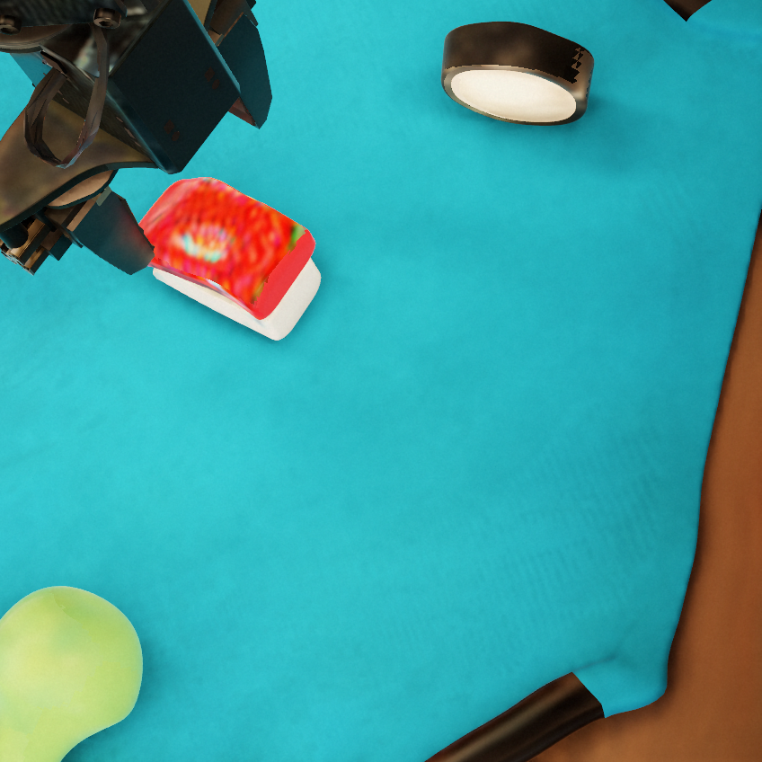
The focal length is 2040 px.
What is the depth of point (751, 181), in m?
0.564
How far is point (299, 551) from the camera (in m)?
0.561
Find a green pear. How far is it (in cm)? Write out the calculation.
Pixel: (70, 690)
Opposite edges: (58, 586), (69, 751)
Size in pixels = √((69 − 58)² + (751 − 586)²) = 165 px
Actual size ≈ 4.4 cm
Distance from the camera = focal length × actual size ÷ size in pixels = 2040 × 4.4 ÷ 165 = 54.4 cm
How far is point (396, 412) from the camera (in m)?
0.569
